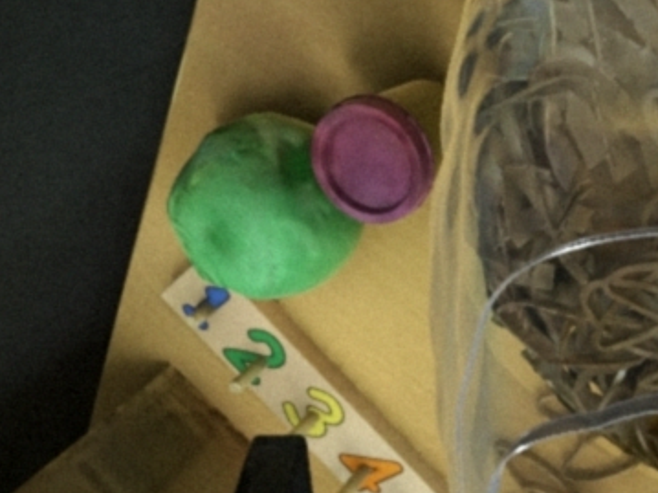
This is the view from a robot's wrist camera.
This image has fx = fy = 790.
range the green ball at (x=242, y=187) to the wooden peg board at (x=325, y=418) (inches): 6.6
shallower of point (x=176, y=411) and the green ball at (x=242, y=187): green ball at (x=242, y=187)
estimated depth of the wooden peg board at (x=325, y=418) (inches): 17.1
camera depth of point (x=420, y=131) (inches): 11.3
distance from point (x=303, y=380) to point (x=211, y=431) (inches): 3.6
